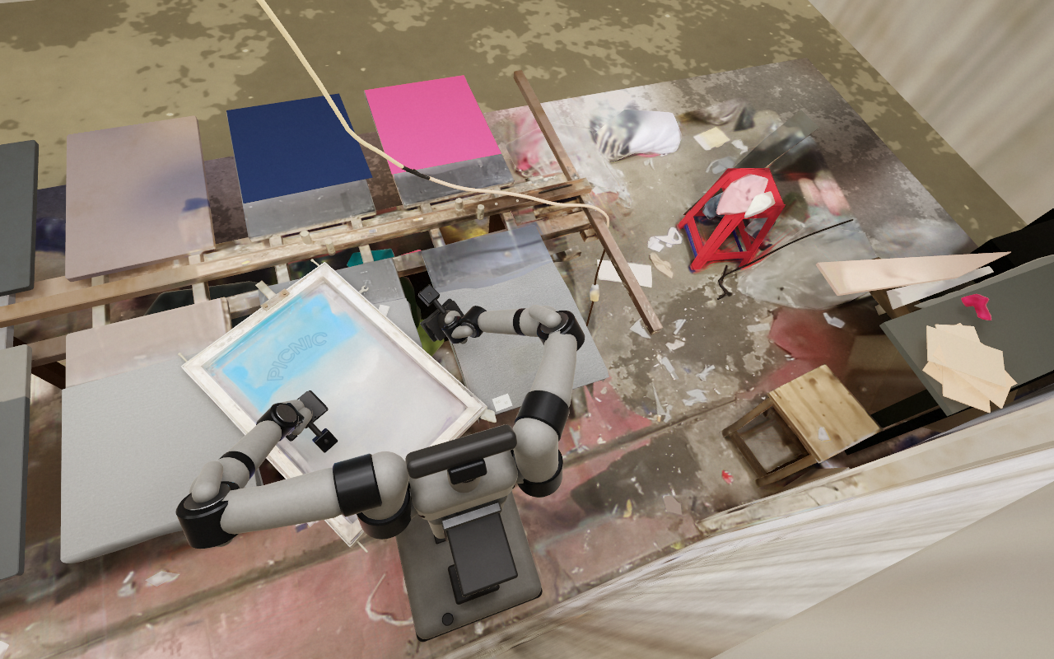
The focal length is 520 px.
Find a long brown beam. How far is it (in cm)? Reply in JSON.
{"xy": [128, 287], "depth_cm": 150.7}
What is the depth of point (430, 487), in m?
0.917
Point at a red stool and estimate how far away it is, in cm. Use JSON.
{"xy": [744, 183], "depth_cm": 256.8}
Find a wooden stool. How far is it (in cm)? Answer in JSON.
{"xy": [844, 429], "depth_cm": 198.5}
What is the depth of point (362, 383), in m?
1.453
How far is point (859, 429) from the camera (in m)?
1.991
